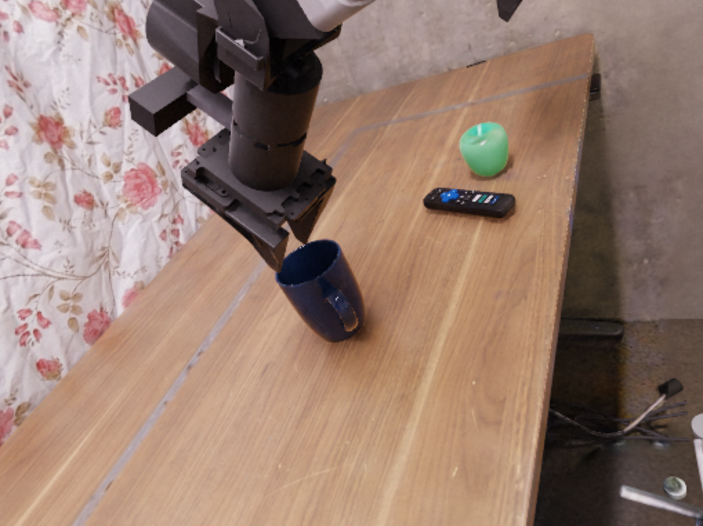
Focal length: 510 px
[INFO] shallower of the mug near x=319, y=300 and the green apple near x=486, y=142: the mug
[INFO] depth at the black tv remote near x=435, y=200: 74.2 cm
[INFO] closer: pixel x=11, y=373 or pixel x=692, y=238: pixel x=11, y=373
